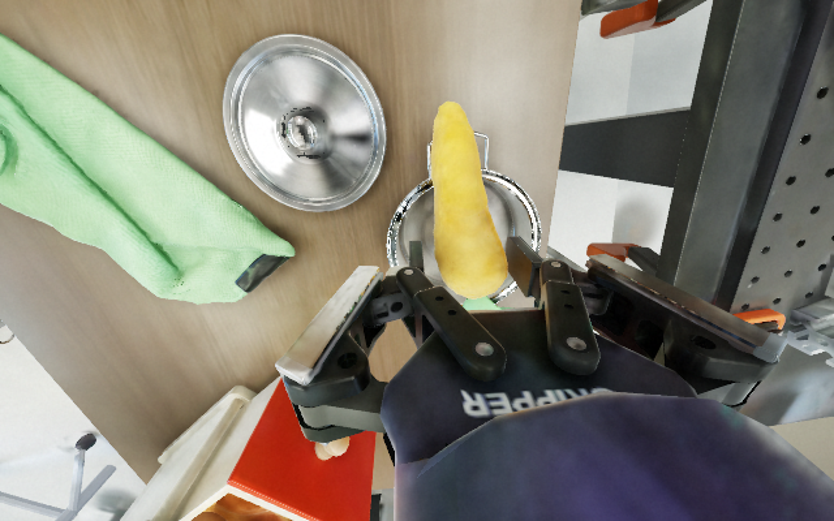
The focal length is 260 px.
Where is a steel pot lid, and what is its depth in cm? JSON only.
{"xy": [297, 119], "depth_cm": 15.4}
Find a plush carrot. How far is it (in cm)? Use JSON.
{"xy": [473, 275], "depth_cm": 14.8}
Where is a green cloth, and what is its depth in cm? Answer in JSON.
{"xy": [52, 177], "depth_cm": 15.9}
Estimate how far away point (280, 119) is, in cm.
16.1
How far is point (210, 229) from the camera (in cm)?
18.0
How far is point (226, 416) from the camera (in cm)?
23.3
